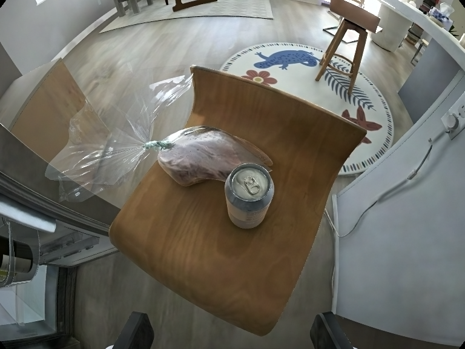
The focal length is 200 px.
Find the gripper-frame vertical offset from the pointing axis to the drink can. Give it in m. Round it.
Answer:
up by 0.02
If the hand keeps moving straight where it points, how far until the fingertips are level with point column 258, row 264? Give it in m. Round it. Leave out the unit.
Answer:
0.20
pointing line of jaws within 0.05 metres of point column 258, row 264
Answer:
No.
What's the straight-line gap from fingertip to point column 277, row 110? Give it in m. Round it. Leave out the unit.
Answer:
0.32
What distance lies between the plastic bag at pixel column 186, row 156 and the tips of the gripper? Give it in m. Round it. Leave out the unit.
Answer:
0.24
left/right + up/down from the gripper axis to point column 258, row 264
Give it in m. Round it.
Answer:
right by 0.04, then down by 0.10
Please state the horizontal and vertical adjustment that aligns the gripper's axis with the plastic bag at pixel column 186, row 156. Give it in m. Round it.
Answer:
left by 0.07, then up by 0.07
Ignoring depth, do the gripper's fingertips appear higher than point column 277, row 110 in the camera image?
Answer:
No.
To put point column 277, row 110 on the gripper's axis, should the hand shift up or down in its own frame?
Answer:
up
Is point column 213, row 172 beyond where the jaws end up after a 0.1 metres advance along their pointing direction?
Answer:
Yes.
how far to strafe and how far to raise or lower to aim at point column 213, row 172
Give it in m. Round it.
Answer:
left by 0.03, then up by 0.05
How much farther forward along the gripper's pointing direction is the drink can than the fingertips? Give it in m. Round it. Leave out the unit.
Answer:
0.15
